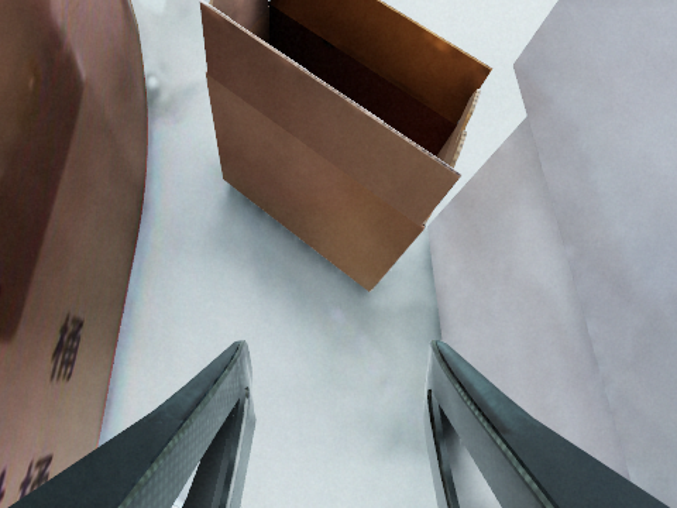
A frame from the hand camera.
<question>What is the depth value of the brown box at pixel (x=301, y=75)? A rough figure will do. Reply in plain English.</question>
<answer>9 inches, roughly.</answer>
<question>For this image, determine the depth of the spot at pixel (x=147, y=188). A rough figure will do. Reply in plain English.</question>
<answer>That's 16 inches.</answer>
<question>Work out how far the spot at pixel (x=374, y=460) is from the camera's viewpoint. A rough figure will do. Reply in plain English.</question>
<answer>Roughly 14 inches.</answer>
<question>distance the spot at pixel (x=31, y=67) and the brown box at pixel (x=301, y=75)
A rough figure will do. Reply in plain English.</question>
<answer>Around 6 inches.</answer>
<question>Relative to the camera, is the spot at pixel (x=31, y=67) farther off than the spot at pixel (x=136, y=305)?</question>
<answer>no</answer>
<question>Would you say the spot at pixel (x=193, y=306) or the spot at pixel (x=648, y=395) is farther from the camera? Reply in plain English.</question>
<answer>The more distant is the spot at pixel (x=193, y=306).</answer>
